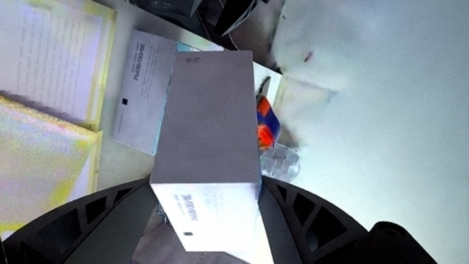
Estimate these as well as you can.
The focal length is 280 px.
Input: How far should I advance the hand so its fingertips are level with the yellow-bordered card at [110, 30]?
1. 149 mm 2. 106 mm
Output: 2
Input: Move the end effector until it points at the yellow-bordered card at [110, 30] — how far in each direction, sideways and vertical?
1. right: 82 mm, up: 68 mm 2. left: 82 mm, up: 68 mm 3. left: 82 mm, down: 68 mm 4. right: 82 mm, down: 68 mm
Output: 2
